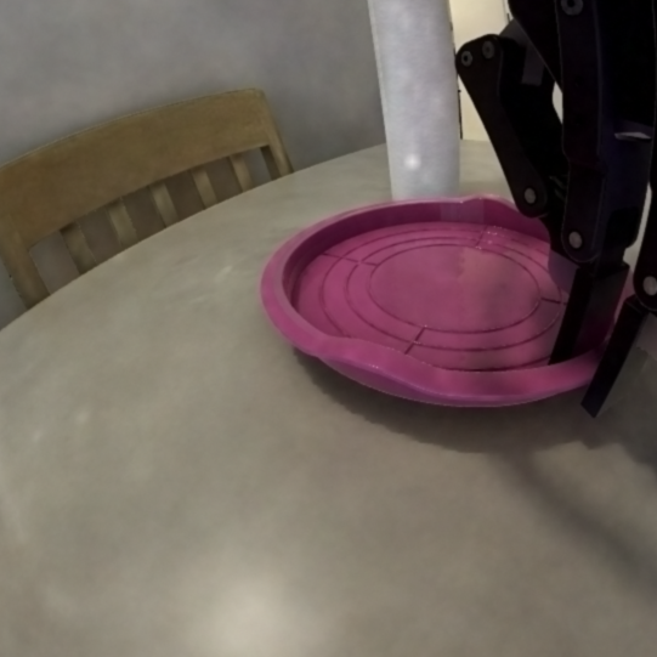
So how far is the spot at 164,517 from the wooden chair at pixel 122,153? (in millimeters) 407 mm
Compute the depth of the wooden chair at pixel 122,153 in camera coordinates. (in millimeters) 332 mm
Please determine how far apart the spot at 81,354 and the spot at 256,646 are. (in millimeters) 179 mm
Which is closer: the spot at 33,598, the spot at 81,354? the spot at 33,598
